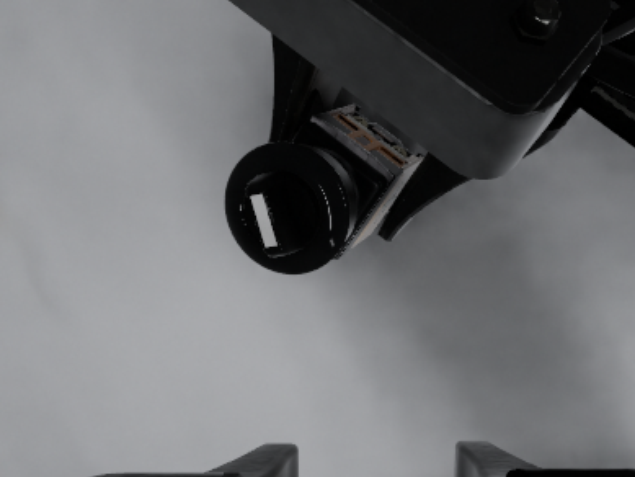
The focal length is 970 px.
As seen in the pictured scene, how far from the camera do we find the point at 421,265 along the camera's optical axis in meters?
0.298

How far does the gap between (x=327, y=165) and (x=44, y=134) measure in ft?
0.434

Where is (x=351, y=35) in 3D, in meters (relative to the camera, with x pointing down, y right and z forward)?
(-0.030, 0.005, 0.141)

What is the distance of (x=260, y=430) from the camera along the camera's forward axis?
0.320 m

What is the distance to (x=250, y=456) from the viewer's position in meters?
0.173

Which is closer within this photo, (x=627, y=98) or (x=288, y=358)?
(x=627, y=98)

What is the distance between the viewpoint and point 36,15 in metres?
0.320

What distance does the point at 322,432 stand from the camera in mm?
314

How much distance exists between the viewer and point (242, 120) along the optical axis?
307 mm

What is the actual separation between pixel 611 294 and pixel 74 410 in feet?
0.599

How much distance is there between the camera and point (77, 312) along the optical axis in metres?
0.331

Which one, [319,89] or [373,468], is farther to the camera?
[373,468]

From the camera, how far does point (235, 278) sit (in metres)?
0.314

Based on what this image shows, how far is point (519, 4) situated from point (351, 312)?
18.1 cm

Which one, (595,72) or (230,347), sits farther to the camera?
(230,347)

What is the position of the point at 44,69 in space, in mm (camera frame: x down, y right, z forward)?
(-55, -89, 322)

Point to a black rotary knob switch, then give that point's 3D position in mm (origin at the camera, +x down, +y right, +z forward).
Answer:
(345, 159), at (-21, 7, 253)

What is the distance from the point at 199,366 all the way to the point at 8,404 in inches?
2.86
